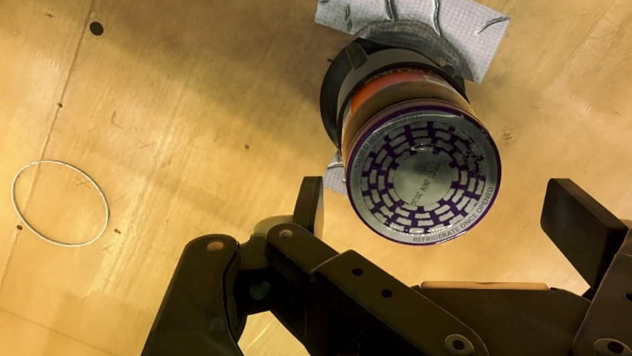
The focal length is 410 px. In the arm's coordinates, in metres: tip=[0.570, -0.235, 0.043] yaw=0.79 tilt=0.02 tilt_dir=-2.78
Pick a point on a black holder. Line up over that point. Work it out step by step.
Black holder: at (446, 39)
Going straight down, the gripper lands at: (422, 180)
Offset right in the picture ≈ 0.034 m
Offset up in the picture ≈ 0.045 m
Picture right, in the arm's axes = (cos(yaw), sin(yaw)) = (cos(0.79), sin(0.79)) = (0.704, 0.710)
Picture up, in the arm's axes = (-sin(yaw), cos(yaw)) = (-0.710, 0.704)
Move = offset right × picture right + offset up × picture up = 0.034 × (0.704, 0.710) + 0.045 × (-0.710, 0.704) = (-0.008, 0.056) m
Goal = tip + move = (0.570, -0.235) + (-0.008, 0.056) = (0.562, -0.179) m
Length of the move = √((-0.008)² + 0.056²) = 0.057 m
Lined up before moving (within 0.02 m)? 0.057 ≥ 0.02, so no
